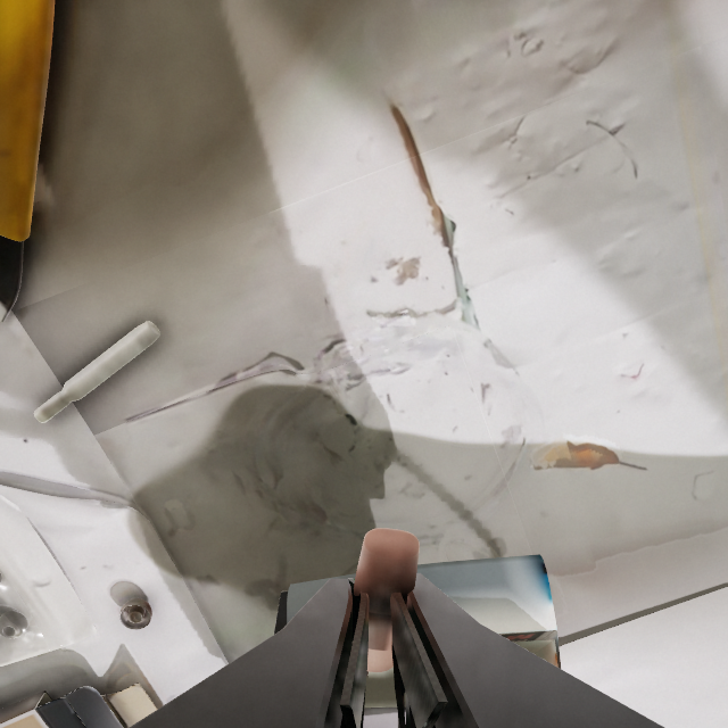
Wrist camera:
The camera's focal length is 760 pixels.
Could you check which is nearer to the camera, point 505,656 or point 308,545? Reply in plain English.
Point 505,656 is closest.
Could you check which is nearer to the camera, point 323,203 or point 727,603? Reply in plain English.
Point 323,203 is closest.
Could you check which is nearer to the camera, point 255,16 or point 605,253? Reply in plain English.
Point 255,16 is closest.
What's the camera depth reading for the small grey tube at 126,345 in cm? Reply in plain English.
28.5 cm or so.
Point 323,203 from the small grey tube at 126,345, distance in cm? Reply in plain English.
Looks like 9.1 cm.
